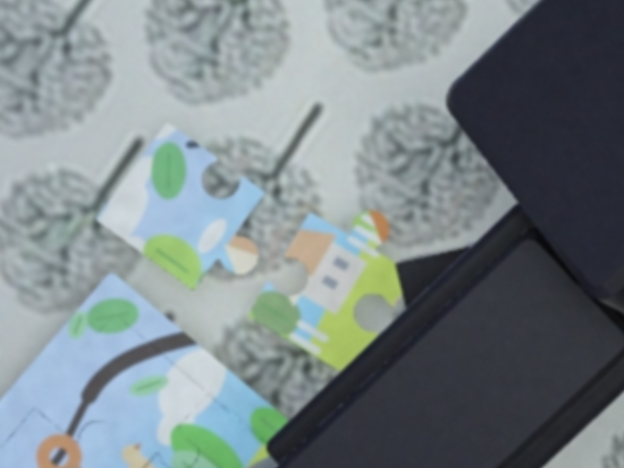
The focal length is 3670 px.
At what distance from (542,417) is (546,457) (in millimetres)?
16

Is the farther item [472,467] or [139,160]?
[139,160]

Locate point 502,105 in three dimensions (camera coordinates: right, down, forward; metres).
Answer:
(0.050, -0.034, 0.970)

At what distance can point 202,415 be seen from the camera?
4.126ft

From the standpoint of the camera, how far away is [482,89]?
97.5 centimetres

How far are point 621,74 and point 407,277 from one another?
102 millimetres

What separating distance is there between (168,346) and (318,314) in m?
0.05

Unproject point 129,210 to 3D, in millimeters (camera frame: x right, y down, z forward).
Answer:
(-63, -8, 1268)

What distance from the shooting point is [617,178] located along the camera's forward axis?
94.7cm

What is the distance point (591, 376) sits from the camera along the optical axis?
97.9cm

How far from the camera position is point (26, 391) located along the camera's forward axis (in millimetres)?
1259

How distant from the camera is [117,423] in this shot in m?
1.26

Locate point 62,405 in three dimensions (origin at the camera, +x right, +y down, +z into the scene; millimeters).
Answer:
(-85, 59, 1258)

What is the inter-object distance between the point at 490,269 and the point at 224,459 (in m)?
0.29

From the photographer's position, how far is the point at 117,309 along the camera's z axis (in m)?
1.26

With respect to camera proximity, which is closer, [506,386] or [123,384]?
[506,386]

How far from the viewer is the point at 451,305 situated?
0.99m

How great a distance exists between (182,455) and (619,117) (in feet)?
1.13

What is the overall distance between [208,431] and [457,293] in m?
0.28

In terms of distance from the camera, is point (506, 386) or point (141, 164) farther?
point (141, 164)

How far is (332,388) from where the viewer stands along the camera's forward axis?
1.00m
